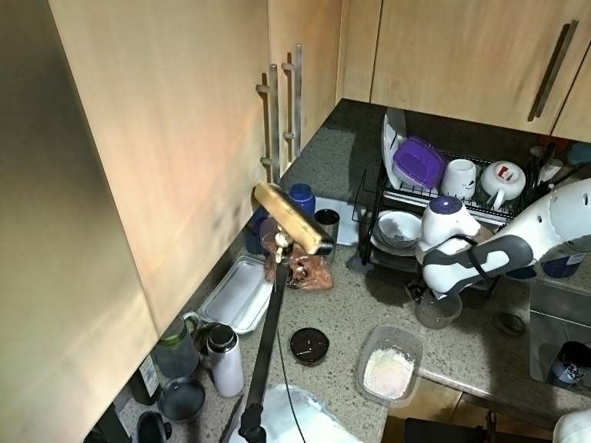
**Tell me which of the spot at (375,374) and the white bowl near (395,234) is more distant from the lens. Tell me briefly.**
The white bowl near (395,234), I'd say.

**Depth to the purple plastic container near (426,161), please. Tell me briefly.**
Close to 132 cm.

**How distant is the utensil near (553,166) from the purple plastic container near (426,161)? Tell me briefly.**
~35 cm

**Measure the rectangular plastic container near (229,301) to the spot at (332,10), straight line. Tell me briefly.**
86 cm or so.

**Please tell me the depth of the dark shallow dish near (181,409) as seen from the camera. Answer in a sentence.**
The depth is 110 cm.

